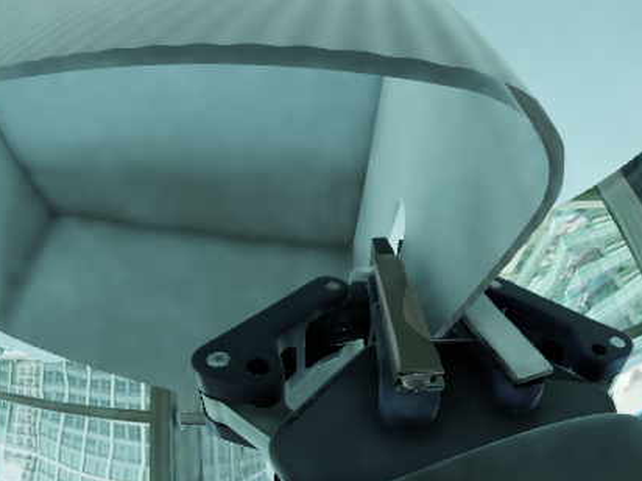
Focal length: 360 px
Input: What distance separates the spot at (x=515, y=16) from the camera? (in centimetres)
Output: 22.5 centimetres.
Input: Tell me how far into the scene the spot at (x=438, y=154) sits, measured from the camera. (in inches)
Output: 3.9 inches from the camera.
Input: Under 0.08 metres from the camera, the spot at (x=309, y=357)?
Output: no
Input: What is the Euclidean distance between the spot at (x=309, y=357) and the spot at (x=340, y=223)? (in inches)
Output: Somewhere around 8.3 inches.
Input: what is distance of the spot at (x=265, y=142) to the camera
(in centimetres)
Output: About 24.9 centimetres from the camera.
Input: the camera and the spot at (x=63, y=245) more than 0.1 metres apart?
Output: yes
